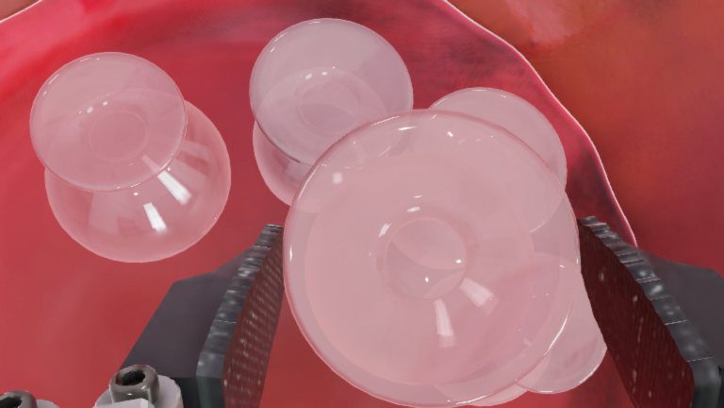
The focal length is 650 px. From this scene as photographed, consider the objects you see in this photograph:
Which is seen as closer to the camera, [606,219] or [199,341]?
[199,341]

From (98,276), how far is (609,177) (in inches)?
10.72

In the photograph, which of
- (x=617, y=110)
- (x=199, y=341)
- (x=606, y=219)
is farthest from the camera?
(x=617, y=110)

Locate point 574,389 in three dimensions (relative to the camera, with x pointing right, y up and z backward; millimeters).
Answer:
(103, -90, -315)

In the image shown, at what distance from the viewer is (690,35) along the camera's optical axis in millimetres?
398

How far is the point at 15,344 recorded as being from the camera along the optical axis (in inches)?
11.54

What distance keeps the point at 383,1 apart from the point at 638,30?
16.5 centimetres

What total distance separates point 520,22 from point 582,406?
0.216 meters

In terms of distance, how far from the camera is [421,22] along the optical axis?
0.341 m

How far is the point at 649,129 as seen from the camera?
0.376m

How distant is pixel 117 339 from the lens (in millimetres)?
300

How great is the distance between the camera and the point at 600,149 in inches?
14.47

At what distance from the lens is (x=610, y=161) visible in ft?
1.202

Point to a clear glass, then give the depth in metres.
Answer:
(420, 241), 0.133 metres

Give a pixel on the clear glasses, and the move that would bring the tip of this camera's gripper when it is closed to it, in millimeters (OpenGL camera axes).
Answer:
(115, 146), offset (-110, 30, -111)

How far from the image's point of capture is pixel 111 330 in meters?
0.301

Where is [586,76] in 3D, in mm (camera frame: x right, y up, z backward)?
(131, 74, -379)

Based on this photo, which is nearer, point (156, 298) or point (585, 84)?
point (156, 298)

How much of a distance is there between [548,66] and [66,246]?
0.275m
